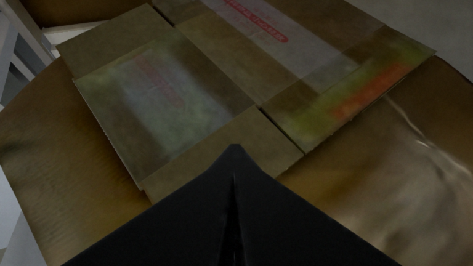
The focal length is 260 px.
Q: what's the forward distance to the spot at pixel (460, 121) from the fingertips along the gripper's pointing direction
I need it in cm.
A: around 8.5 centimeters
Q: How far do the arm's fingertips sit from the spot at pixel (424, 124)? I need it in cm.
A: around 15.8 centimeters
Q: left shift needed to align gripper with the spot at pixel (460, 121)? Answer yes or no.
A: no
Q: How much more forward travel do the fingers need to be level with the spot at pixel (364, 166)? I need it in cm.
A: around 3.8 centimeters
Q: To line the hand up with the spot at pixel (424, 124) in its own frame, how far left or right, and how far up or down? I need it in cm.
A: right: 13.3 centimeters, down: 2.9 centimeters
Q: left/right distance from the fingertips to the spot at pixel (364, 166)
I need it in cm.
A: right: 7.5 centimeters
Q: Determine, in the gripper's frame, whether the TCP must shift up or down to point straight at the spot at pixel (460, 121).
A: down
